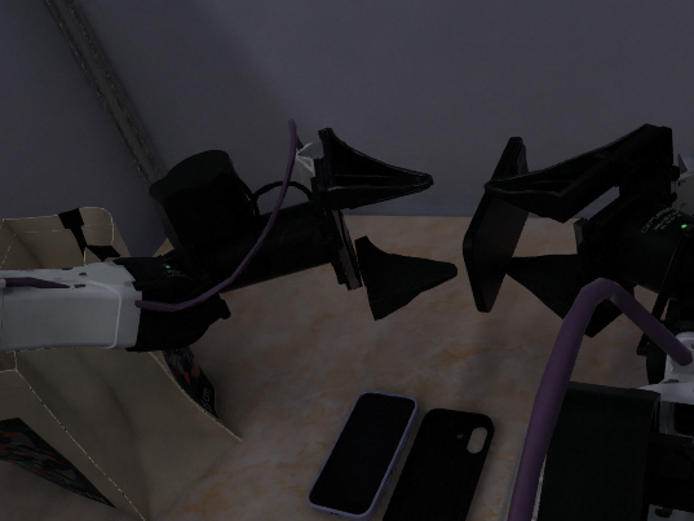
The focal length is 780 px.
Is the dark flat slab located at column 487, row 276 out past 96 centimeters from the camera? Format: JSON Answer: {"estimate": false}
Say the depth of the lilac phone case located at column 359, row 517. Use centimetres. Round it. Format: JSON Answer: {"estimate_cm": 76}
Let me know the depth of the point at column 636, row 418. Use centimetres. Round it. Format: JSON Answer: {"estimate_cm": 24}
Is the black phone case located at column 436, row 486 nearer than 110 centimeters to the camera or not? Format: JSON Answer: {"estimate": true}
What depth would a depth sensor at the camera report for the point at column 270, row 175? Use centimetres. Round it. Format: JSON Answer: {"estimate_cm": 125}
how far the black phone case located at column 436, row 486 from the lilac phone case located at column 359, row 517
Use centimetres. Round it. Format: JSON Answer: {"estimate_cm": 8}
